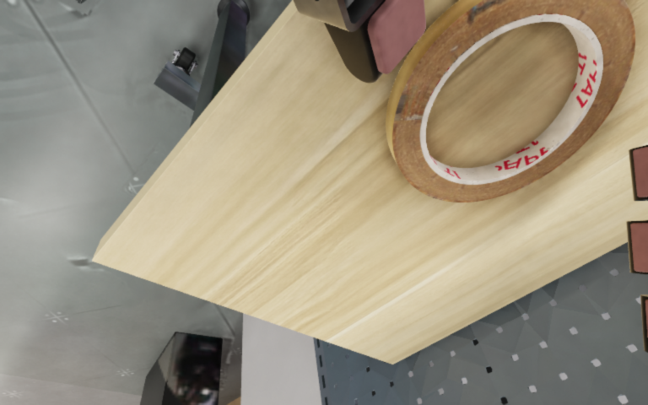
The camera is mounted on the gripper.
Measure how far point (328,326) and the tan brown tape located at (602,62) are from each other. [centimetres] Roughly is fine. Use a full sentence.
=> Going straight from point (328,326) to the tan brown tape located at (602,62) covers 24cm.
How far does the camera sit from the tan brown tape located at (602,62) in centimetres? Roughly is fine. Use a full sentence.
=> The z-distance from the camera to the tan brown tape located at (602,62) is 15cm.
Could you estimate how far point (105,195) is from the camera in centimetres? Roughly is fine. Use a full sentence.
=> The depth at point (105,195) is 91cm.
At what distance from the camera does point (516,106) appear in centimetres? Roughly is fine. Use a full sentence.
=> From the lens, point (516,106) is about 17cm away.
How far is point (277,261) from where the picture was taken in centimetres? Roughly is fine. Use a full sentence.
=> The camera sees point (277,261) at a depth of 22cm.
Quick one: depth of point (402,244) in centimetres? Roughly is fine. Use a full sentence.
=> Measured from the camera, point (402,244) is 23cm away.
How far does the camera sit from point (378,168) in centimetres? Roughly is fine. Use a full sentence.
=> Relative to the camera, point (378,168) sits at a depth of 18cm.
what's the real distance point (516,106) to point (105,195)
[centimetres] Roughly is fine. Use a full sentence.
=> A string stretched from point (516,106) to point (105,195) would measure 100cm.
